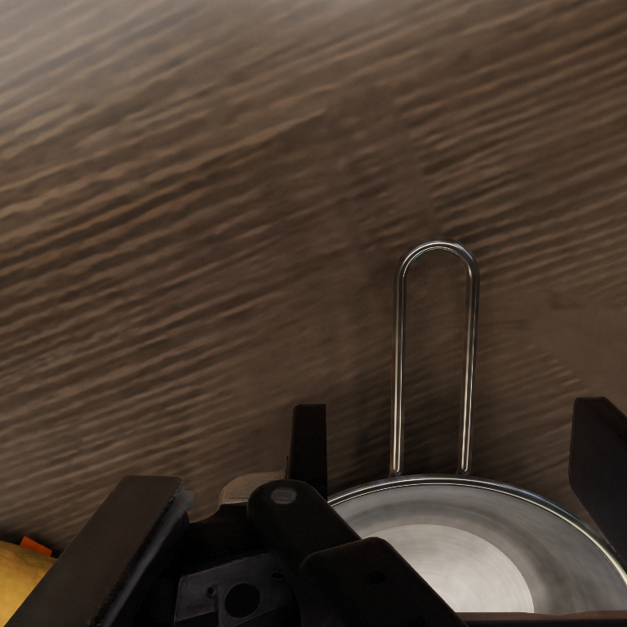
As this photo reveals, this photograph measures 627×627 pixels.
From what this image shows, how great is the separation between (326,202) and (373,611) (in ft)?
0.478

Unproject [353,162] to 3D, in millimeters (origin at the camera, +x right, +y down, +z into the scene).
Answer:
(11, -43, 211)

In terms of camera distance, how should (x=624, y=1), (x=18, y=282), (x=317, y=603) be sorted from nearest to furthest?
(x=317, y=603)
(x=624, y=1)
(x=18, y=282)

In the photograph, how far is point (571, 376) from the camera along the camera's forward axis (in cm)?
22.8

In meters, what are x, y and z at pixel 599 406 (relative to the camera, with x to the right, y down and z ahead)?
(0.060, 0.020, 0.154)

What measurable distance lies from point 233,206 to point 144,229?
0.089 feet

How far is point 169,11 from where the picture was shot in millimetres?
200

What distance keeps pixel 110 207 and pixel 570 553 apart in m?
0.174

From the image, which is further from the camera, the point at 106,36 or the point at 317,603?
the point at 106,36

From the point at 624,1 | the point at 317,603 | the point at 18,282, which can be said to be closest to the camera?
the point at 317,603

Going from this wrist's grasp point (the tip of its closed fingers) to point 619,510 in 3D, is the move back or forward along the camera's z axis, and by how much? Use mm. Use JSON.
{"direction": "back", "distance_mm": 28}

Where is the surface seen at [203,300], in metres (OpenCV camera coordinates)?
(-0.033, -0.004, 0.222)

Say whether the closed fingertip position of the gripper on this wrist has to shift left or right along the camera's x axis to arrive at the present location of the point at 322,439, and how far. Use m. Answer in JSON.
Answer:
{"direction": "left", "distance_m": 0.028}

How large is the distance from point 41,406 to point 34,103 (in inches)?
3.61

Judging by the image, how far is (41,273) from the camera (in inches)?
8.66

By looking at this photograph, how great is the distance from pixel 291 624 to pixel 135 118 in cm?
14.5

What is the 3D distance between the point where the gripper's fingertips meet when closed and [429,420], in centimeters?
6.4

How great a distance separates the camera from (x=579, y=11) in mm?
200

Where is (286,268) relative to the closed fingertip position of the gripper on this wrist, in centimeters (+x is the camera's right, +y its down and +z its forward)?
(-3.7, -4.0, 5.1)

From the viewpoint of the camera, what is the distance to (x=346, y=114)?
0.680 feet

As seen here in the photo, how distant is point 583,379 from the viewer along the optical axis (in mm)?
228

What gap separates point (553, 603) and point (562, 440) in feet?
0.191

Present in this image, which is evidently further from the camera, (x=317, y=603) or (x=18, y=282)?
(x=18, y=282)

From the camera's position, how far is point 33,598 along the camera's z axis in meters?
0.088

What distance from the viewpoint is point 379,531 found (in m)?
0.241

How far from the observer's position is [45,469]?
0.237 m
